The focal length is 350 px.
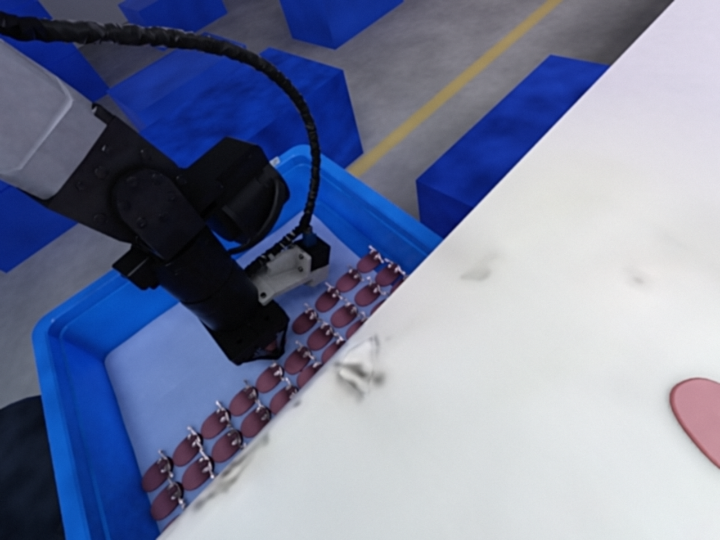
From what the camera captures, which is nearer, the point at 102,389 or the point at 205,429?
the point at 205,429

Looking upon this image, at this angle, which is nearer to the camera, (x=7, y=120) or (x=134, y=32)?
(x=7, y=120)

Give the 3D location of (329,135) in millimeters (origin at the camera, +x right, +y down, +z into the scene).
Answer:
(-105, -472, 1238)

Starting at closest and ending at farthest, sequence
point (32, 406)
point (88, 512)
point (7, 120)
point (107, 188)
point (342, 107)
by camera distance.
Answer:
point (7, 120) < point (107, 188) < point (88, 512) < point (32, 406) < point (342, 107)

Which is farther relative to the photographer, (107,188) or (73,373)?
(73,373)

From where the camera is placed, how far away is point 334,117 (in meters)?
1.212

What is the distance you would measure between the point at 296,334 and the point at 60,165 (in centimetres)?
29.6

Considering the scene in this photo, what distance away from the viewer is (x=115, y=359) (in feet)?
1.520

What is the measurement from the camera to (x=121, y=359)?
462mm

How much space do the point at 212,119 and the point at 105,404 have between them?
0.992 m

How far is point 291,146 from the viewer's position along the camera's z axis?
1149mm

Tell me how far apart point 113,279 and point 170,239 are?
0.916ft

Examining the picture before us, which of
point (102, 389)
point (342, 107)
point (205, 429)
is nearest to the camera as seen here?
point (205, 429)

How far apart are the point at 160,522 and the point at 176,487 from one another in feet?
0.111

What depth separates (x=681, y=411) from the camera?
12.5 cm

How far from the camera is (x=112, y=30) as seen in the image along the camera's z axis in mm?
193

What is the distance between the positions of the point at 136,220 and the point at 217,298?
0.103 metres

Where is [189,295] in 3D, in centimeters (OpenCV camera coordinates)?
(-13.2, 1.9, 27.5)

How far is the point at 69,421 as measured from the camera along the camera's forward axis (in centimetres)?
34.2

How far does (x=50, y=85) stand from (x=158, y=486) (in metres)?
0.371

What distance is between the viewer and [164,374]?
0.435m

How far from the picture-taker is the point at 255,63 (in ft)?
0.857

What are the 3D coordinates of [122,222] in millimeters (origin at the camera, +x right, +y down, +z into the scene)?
(-136, -27, 202)
